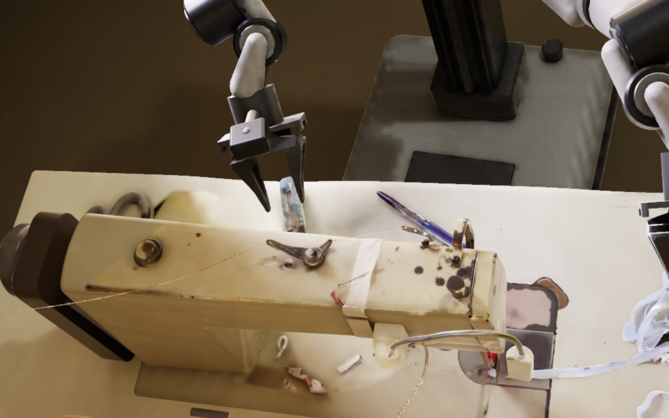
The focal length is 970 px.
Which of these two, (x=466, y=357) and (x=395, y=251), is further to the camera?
(x=466, y=357)

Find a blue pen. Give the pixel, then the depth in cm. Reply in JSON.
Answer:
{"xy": [433, 226], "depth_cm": 112.4}

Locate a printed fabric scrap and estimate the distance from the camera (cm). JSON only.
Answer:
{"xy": [315, 385], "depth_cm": 107.8}

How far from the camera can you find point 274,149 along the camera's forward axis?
113.6 cm

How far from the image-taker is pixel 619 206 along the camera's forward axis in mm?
1091

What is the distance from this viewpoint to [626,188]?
194.9 cm

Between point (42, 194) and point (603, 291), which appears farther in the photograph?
point (42, 194)

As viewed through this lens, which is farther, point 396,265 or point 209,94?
point 209,94

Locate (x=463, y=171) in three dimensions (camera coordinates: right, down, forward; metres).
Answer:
(0.242, -0.071, 1.826)

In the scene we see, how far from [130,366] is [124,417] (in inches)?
2.40

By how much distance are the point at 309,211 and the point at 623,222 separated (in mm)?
370

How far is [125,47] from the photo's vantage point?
2481mm

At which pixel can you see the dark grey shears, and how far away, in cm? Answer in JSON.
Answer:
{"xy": [143, 204], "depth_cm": 124.7}

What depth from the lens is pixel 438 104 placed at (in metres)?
1.877

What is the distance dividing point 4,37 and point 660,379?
6.965 ft

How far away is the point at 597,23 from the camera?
3.349ft

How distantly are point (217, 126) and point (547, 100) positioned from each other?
80.9 centimetres

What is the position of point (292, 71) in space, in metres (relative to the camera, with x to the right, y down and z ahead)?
(-0.100, -0.326, 2.305)

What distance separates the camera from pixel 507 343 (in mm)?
1051

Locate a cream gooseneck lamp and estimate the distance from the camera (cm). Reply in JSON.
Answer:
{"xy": [385, 344], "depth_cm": 88.3}

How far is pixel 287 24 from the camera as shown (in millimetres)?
2375
